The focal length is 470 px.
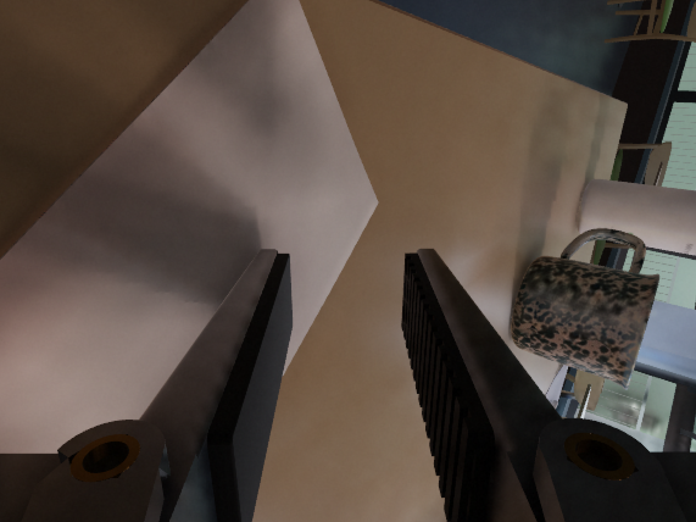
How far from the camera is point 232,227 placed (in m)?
0.10

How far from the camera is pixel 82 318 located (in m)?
0.08

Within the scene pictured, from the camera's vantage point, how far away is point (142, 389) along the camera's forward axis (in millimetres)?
95

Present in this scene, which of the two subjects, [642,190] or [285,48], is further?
[642,190]

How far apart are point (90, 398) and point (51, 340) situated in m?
0.01

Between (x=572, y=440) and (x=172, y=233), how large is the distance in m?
0.08

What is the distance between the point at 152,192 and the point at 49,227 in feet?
0.06

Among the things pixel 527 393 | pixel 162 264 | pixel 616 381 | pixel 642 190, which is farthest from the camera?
pixel 642 190

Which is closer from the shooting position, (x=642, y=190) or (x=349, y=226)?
(x=349, y=226)

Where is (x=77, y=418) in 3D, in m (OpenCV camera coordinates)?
(-0.050, 0.029, 0.085)

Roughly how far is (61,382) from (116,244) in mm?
26

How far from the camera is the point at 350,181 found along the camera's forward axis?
0.461ft

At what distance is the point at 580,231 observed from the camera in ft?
1.78

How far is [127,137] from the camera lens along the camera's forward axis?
0.08m

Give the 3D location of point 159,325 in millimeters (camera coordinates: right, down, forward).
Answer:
(-39, 13, 95)

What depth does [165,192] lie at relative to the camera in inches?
3.52

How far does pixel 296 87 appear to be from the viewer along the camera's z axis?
11.2cm

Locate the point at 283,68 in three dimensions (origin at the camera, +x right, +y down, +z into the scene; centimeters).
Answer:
(-1.5, -4.4, 10.7)

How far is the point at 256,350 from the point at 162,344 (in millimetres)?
36

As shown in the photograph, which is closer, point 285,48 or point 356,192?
point 285,48

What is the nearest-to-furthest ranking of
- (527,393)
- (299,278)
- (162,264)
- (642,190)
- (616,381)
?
(527,393) < (162,264) < (299,278) < (616,381) < (642,190)

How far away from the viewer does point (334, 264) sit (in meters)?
0.14

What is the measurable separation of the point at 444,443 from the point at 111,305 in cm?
6.3
